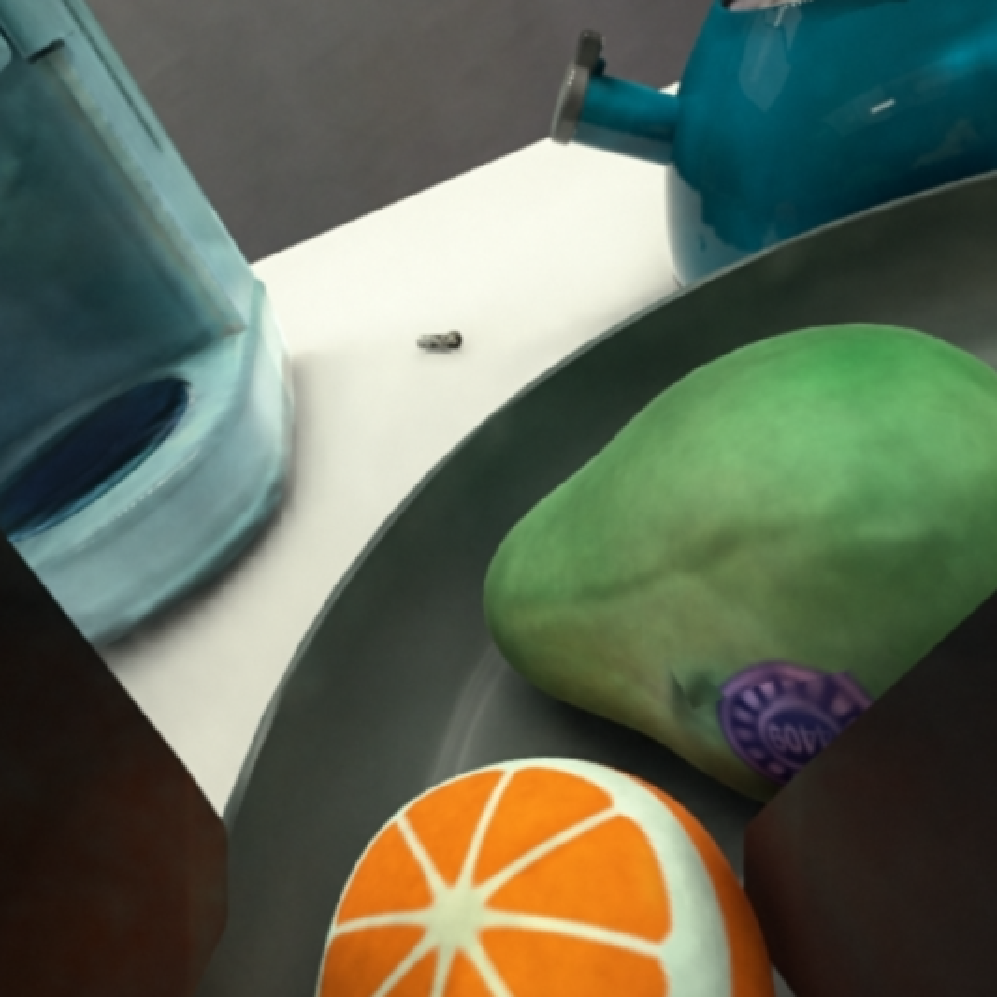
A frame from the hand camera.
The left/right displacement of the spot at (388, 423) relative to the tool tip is 2.4 cm left.
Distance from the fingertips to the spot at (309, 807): 4.7 cm.
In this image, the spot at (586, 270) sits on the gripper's right.
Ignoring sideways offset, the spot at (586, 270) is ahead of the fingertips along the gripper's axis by 20.3 cm.
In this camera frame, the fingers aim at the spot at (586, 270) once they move up.
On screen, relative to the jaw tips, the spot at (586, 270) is higher.
